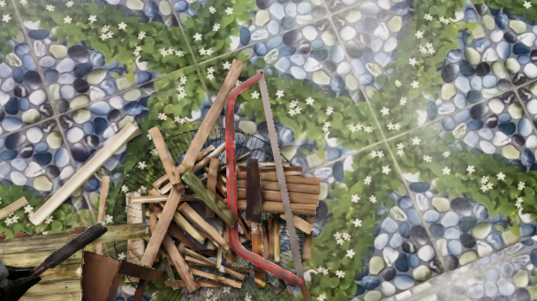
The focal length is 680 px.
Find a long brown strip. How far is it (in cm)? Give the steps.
Location: (155, 245)
Edge pixels: (143, 264), (237, 59)
Size in pixels = sqrt((237 - 143)^2 + (264 - 59)^2) = 226 px
Real size ≈ 59.6 cm
Distance = focal length * real size / size in pixels = 680 * 59.6 / 226 = 179.3 cm
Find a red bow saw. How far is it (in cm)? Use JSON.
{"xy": [287, 210], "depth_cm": 173.8}
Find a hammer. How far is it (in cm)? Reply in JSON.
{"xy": [99, 228], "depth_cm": 132.3}
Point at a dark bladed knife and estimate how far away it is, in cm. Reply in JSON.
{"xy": [256, 212], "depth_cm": 174.5}
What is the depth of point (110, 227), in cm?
140.0
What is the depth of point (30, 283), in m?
1.300
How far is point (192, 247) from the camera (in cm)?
175.1
